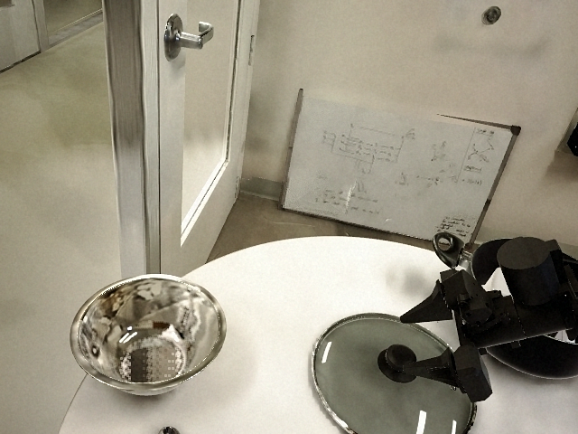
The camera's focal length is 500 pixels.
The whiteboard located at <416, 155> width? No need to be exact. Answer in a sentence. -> I'd estimate 54 centimeters.
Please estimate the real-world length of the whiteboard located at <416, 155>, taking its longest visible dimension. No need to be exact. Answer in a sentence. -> That's around 91 centimeters.
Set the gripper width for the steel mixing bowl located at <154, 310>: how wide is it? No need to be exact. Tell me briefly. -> roughly 19 centimeters
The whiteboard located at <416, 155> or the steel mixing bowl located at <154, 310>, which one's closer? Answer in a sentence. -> It's the steel mixing bowl.
